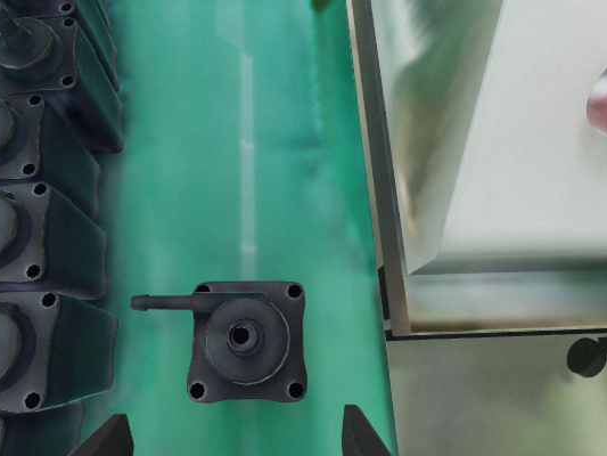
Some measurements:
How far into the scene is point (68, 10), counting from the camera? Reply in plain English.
Depth: 18.1 cm.

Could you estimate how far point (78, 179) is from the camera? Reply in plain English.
It's roughly 19.1 cm from the lens.

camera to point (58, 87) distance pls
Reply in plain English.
About 16.7 cm from the camera.

